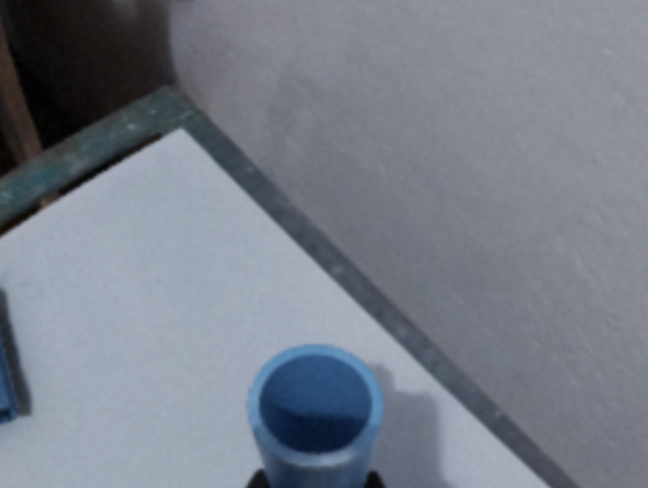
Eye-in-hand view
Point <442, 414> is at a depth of 251 millimeters.
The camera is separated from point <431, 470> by 236 millimeters.
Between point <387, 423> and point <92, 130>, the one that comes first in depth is point <387, 423>.
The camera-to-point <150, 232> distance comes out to 280 millimeters.
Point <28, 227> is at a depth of 269 millimeters.
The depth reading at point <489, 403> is 276 millimeters.
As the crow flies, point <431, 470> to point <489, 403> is 59 millimeters.
